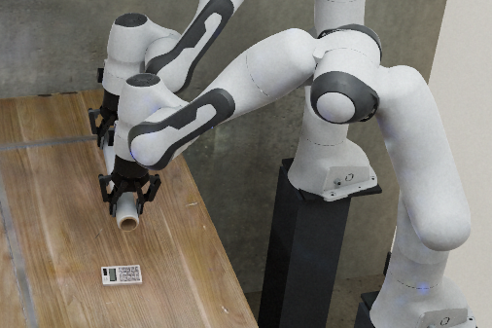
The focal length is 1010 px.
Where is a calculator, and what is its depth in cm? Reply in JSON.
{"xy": [123, 278], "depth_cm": 220.3}
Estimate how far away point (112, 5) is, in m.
2.69
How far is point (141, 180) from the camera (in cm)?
217.8
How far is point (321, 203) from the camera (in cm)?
250.5
